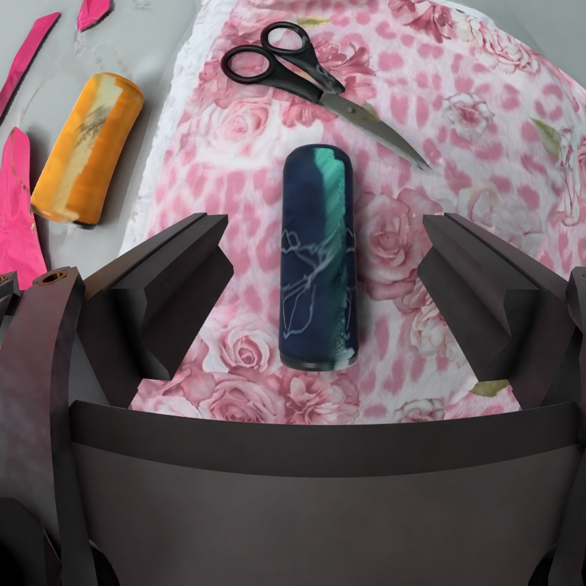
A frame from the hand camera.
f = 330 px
What would you say the width of the dark navy cylinder located at (319, 265) is in cm?
3.5cm
how far between the large orange cylinder located at (102, 108) and the dark navy cylinder located at (319, 265)
Give it in cm.
15.2cm
What's the overall length of the dark navy cylinder located at (319, 265) in cm?
10.3cm
Please estimate how far the bright pink fabric scrap located at (101, 2) lies from the black handled scissors located at (344, 108). Give it in cm.
24.5cm
